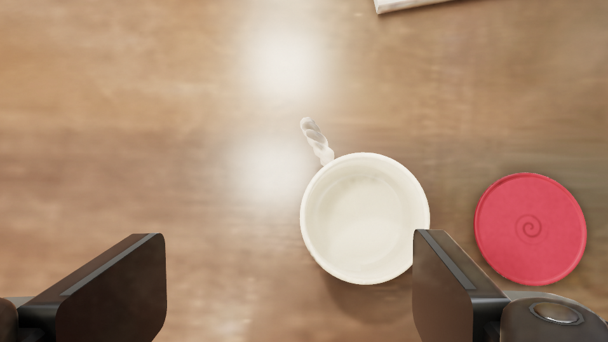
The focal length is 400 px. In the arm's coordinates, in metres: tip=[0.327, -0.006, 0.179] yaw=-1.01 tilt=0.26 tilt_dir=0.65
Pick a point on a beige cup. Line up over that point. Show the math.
Beige cup: pixel (358, 221)
Where the gripper would land: (320, 234)
Error right in the image ≈ 0.030 m
Error up in the image ≈ 0.011 m
Image right, in the arm's axes = (cos(yaw), sin(yaw)) = (cos(-1.01), sin(-1.01)) = (0.532, -0.847)
Image up, in the arm's axes = (-sin(yaw), cos(yaw)) = (0.847, 0.532)
Move = error right × image right + error up × image up = 0.030 × (0.532, -0.847) + 0.011 × (0.847, 0.532) = (0.025, -0.020) m
Goal = tip + move = (0.327, -0.006) + (0.025, -0.020) = (0.352, -0.026) m
Distance to move = √(0.025² + (-0.020)²) = 0.032 m
Already lined up (within 0.02 m)? 0.032 ≥ 0.02, so no
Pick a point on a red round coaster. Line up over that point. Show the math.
Red round coaster: pixel (515, 216)
Where the gripper would land: (320, 234)
Error right in the image ≈ 0.157 m
Error up in the image ≈ 0.015 m
Image right, in the arm's axes = (cos(yaw), sin(yaw)) = (cos(-1.01), sin(-1.01)) = (0.532, -0.847)
Image up, in the arm's axes = (-sin(yaw), cos(yaw)) = (0.847, 0.532)
Move = error right × image right + error up × image up = 0.157 × (0.532, -0.847) + 0.015 × (0.847, 0.532) = (0.096, -0.125) m
Goal = tip + move = (0.327, -0.006) + (0.096, -0.125) = (0.423, -0.131) m
Distance to move = √(0.096² + (-0.125)²) = 0.158 m
Already lined up (within 0.02 m)? 0.158 ≥ 0.02, so no
